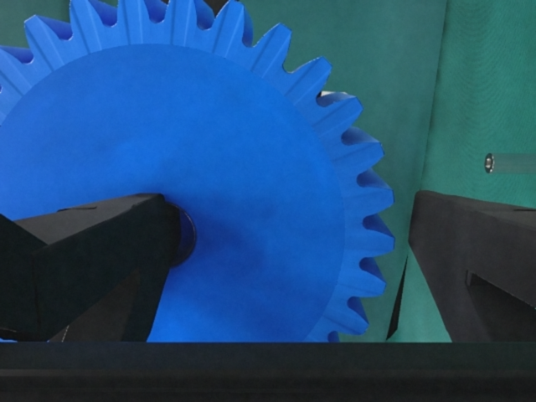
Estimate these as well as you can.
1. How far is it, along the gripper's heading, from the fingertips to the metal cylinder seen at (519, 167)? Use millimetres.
roughly 179 mm
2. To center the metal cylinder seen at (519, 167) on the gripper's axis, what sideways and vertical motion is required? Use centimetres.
right 13.7 cm / down 2.3 cm
